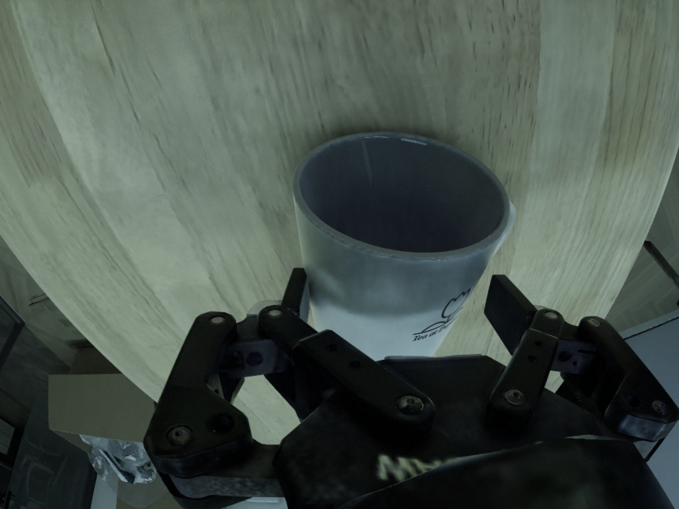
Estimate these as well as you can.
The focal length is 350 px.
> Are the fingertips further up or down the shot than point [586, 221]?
The fingertips are further down in the shot.
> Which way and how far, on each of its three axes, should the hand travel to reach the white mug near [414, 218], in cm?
To get to the white mug near [414, 218]: 1.1 centimeters to the right, 2.4 centimeters up and 2.5 centimeters forward.
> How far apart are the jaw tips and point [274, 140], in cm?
About 9.0 centimeters.
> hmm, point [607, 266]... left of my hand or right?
From what I can see, right.
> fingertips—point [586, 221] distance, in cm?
14.9 centimeters away.
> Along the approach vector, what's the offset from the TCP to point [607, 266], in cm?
Approximately 6.1 centimeters.
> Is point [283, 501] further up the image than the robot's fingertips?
No.
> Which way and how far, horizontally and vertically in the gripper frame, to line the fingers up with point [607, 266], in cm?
Aligning the claw with point [607, 266] in the gripper's frame takes 19.3 centimeters to the right and 2.1 centimeters down.
